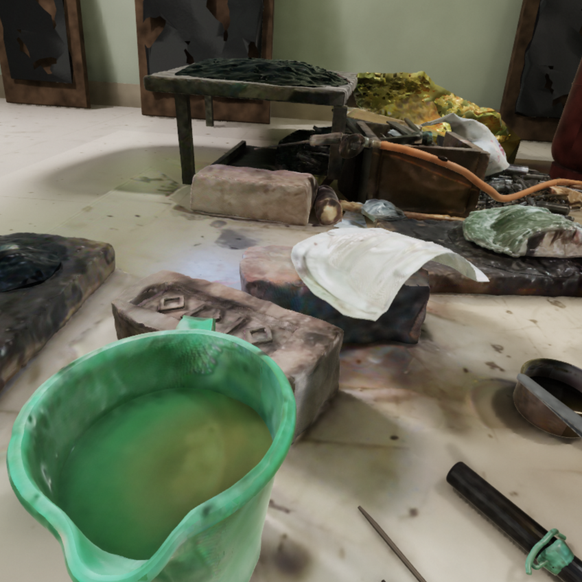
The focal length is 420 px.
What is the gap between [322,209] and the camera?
2.892 feet

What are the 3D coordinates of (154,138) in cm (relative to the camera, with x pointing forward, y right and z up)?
(160.0, -50.7, 56.7)

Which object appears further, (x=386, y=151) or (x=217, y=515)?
(x=386, y=151)

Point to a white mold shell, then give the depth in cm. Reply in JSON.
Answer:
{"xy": [324, 259], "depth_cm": 53.5}

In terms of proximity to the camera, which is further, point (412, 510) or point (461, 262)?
point (461, 262)

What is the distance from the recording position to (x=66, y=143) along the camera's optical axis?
4.775 feet

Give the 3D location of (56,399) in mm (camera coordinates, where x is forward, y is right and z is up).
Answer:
(248, -137, -64)

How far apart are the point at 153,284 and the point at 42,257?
0.214 meters

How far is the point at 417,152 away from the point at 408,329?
47.4 centimetres

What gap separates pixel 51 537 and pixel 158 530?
154mm

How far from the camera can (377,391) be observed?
1.511ft

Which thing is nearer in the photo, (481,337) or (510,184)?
(481,337)

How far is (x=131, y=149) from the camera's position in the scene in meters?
1.417

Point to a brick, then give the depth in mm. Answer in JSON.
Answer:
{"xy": [282, 205], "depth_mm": 878}

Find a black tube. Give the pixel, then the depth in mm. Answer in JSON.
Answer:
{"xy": [470, 486], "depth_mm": 337}

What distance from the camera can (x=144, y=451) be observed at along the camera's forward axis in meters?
0.261

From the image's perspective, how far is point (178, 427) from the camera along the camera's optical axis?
0.915 ft

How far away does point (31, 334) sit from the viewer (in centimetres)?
47.4

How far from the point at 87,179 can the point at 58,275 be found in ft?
2.085

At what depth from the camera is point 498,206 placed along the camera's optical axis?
1.058 meters
